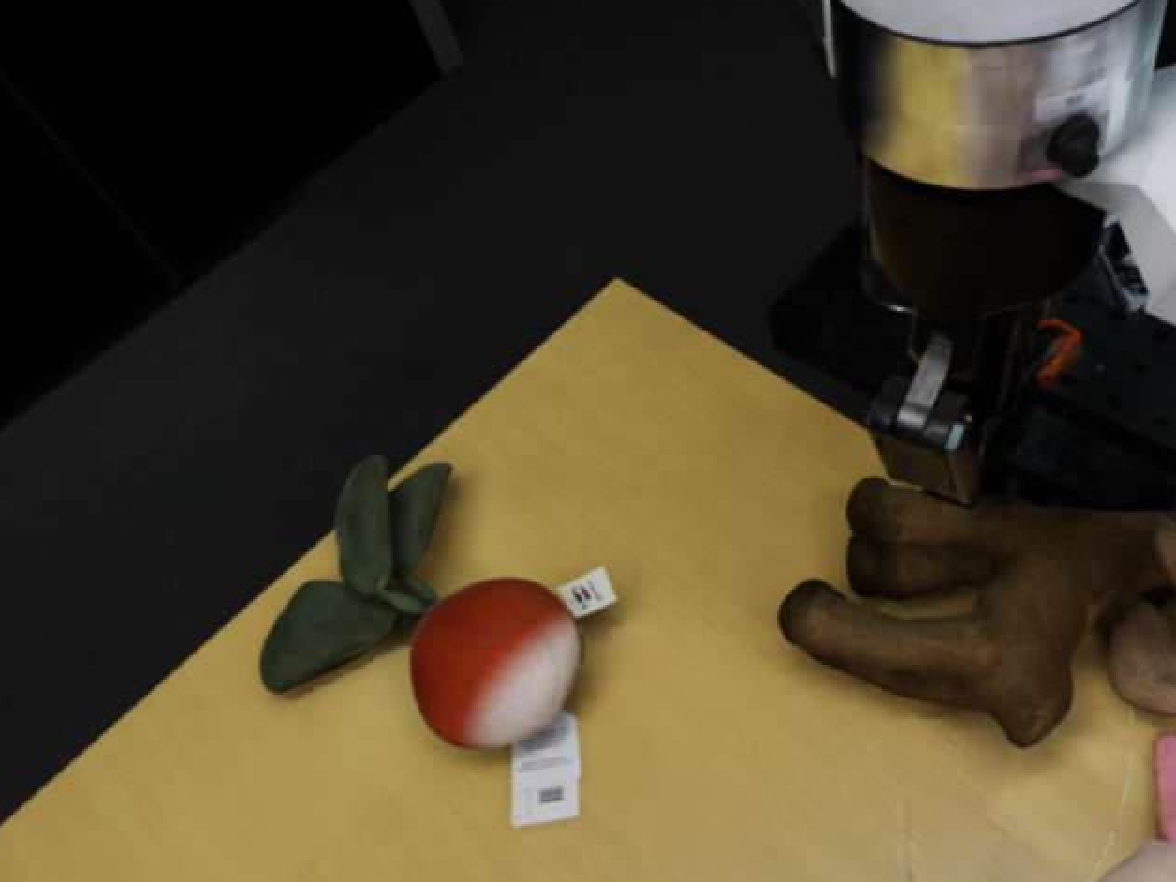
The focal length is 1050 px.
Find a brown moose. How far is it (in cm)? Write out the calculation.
Position in the image: (1060, 588)
Edge pixels: (1019, 498), (1038, 743)
Span in the image = √((1038 - 1019)² + (743 - 498)²) = 246 px
True span ≈ 10.4 cm
Distance from the camera = focal length · true span / span in the image = 1050 · 10.4 / 246 = 44.4 cm
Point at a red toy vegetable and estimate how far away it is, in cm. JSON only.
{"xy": [493, 682], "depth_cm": 47.3}
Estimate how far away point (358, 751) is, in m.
0.529
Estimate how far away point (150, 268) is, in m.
1.936
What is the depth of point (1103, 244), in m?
0.575
